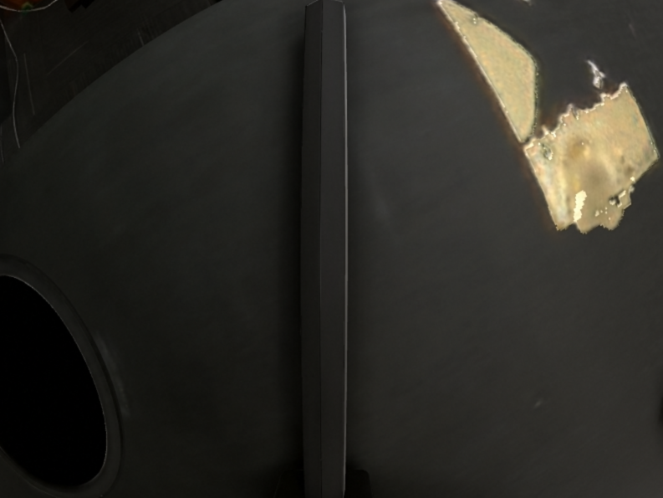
Range to point <429, 145>?
=> The range from the camera to point <429, 145> is 0.075 m.
Point <410, 164> — depth?
=> Measured from the camera, point <410, 164> is 0.075 m away.
How far does the camera sit from point <645, 493>?
=> Point <645, 493> sits 0.078 m from the camera.
Distance, point <266, 180> to point <164, 179>?
=> From point <266, 180> to point <164, 179> it is 0.024 m.
Tell me the distance from the viewpoint to point <266, 180>.
=> Seen from the camera, point <266, 180> lies at a depth of 0.075 m.
So how far is point <429, 145> from point <645, 493>?
=> Between point <429, 145> and point <645, 493>, the distance is 0.151 m.
